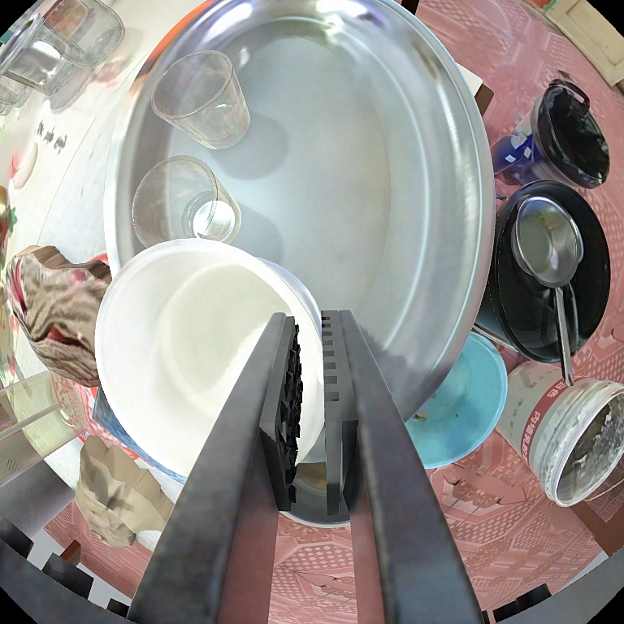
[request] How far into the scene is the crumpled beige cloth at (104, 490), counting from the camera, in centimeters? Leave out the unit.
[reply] 18.8
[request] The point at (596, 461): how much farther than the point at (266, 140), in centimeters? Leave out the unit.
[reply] 26.0
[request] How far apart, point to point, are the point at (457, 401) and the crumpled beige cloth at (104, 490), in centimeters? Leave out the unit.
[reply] 81.7
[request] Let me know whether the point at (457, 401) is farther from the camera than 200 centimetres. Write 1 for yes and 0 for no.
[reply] 0
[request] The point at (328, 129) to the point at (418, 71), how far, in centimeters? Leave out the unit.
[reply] 7.6
